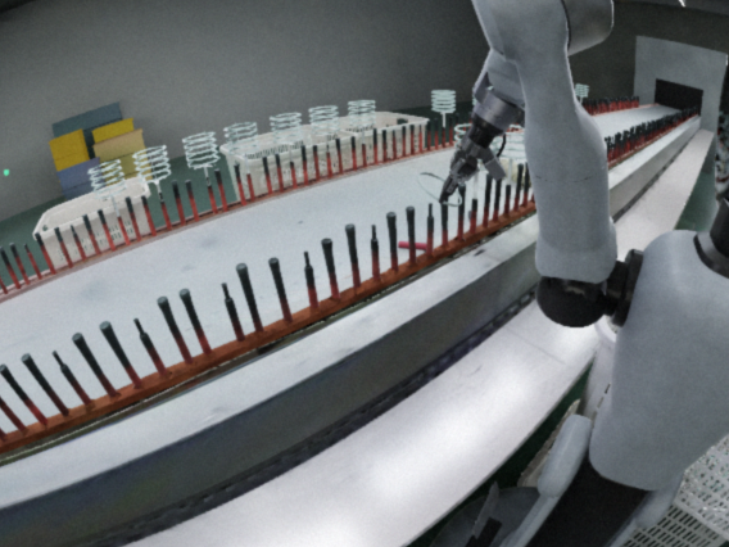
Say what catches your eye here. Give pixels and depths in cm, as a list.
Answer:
- white basket [679, 503]: 60.0 cm
- red peg rack [130, 390]: 53.2 cm

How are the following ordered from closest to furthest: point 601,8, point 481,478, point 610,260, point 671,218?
point 601,8, point 610,260, point 481,478, point 671,218

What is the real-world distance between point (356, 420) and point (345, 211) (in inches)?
25.02

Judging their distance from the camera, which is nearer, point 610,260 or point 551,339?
point 610,260

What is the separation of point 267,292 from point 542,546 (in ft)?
2.63

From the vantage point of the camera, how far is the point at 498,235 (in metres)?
0.97

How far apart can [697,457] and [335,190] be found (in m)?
1.24

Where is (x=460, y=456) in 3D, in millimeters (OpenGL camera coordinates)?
(182, -348, -638)

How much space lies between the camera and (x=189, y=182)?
3.481ft

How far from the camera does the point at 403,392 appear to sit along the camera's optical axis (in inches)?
31.16

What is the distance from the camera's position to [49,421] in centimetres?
45.0

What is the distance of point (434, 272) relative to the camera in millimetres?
841

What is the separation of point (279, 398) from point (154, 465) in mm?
248

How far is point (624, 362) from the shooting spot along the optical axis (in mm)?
387

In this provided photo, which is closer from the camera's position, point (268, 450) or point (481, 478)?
point (481, 478)

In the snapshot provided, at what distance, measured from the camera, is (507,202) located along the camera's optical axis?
0.97 metres

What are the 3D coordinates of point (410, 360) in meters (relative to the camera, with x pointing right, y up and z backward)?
(0.097, -0.185, -0.782)

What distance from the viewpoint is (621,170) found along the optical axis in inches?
56.51
